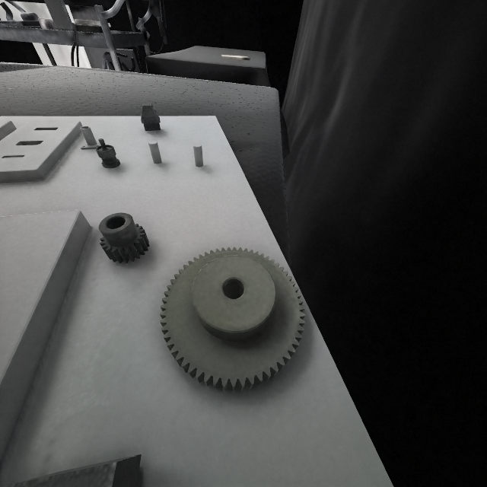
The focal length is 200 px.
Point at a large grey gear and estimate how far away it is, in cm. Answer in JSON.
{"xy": [206, 312], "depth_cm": 7.4}
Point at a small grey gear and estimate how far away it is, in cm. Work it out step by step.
Pixel: (120, 235)
Endpoints: (111, 214), (133, 260)
Size in pixels = √((133 - 111)² + (260 - 214)²) = 51 px
Physical size ≈ 2.6 cm
Distance = focal length × physical size / size in pixels = 200 × 2.6 / 51 = 10.2 cm
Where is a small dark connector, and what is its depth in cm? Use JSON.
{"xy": [106, 163], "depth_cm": 17.5}
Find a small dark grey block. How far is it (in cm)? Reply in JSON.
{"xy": [148, 118], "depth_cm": 23.4}
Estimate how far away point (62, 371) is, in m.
0.07
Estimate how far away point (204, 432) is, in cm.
6.6
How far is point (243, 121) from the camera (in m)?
0.31
